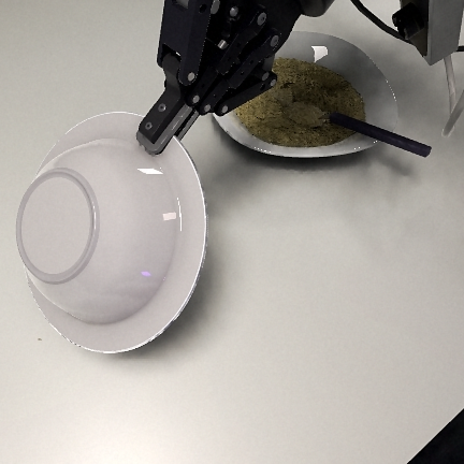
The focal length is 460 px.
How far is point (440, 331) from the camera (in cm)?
41.0
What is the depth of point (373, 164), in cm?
51.6
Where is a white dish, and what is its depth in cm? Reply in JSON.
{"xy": [315, 44], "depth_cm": 57.9}
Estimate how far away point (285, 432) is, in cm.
35.8
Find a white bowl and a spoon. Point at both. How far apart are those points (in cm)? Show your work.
White bowl: at (84, 271), depth ≈ 27.3 cm
Spoon: at (423, 151), depth ≈ 44.6 cm
Offset in the image plane ≈ 30.4 cm
Depth offset = 44.6 - 27.3 = 17.3 cm
Straight-line distance = √(offset in the image plane² + depth offset²) = √(30.4² + 17.3²) = 35.0 cm
